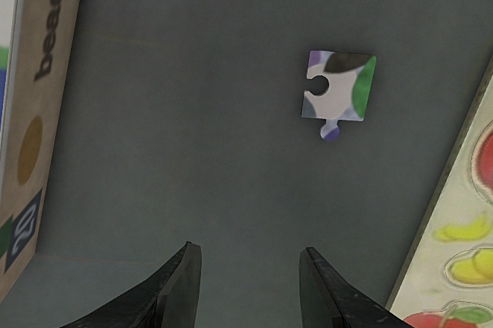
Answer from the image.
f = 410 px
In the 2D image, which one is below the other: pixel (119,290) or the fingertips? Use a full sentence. In the 2D image, pixel (119,290) is below the fingertips.
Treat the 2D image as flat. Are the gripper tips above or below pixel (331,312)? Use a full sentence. In the 2D image, the gripper tips are above pixel (331,312).
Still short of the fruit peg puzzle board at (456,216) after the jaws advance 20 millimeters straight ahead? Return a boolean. true
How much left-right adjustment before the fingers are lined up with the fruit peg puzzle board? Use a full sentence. In the left-right direction, the fruit peg puzzle board is displaced from the claw by 109 millimeters to the right.
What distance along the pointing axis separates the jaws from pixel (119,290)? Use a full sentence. In the gripper's forward direction, the gap from the tips to pixel (119,290) measures 29 millimeters.
